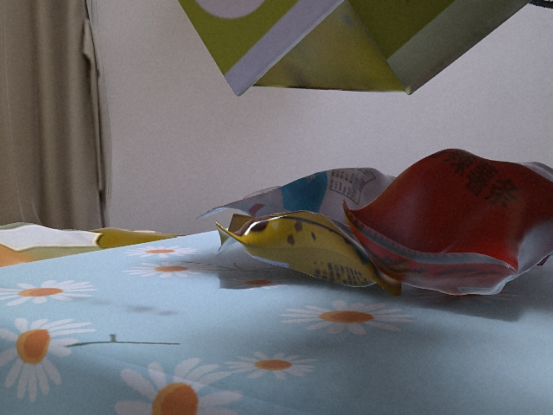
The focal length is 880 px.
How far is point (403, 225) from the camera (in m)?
0.478
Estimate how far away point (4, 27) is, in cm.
186.9
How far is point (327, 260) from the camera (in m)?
0.511
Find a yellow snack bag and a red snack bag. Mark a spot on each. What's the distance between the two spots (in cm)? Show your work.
Yellow snack bag: pixel (298, 233), depth ≈ 51.7 cm
Red snack bag: pixel (441, 240), depth ≈ 47.1 cm
Offset in the image plane ≈ 7.6 cm
Depth offset = 51.7 - 47.1 = 4.6 cm
Straight-line distance = √(offset in the image plane² + depth offset²) = √(7.6² + 4.6²) = 8.9 cm
